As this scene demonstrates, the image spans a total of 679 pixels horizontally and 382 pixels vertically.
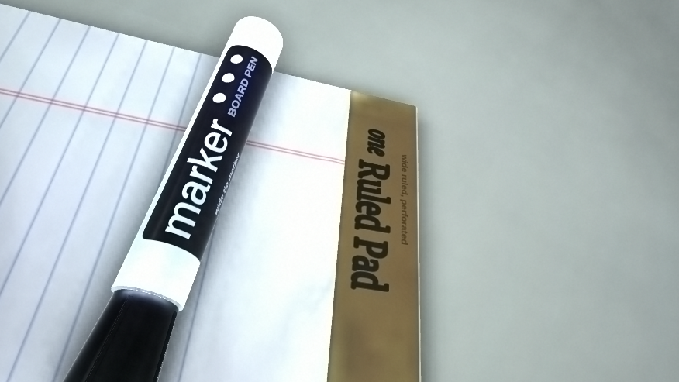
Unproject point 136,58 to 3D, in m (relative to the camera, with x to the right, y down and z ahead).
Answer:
(-0.065, -0.043, 0.152)

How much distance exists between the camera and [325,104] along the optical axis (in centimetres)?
16.4

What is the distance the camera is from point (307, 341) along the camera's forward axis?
125 millimetres

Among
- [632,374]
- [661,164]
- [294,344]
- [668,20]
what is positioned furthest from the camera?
[668,20]

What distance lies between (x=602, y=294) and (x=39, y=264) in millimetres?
175

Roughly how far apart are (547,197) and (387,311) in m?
0.09

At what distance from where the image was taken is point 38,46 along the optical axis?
0.14 m

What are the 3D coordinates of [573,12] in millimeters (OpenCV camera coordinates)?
(128, -98, 246)

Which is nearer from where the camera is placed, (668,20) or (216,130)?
(216,130)

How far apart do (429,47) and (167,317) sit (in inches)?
6.02

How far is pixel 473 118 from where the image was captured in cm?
18.8

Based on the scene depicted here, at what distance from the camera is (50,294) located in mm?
115

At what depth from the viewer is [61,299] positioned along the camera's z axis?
115 mm

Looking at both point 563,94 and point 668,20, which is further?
point 668,20

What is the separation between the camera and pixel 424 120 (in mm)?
180

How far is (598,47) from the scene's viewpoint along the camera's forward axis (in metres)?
0.24

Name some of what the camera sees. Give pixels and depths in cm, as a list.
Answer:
- black white cylinder [235,77]: 13.8 cm

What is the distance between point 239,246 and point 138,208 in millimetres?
29
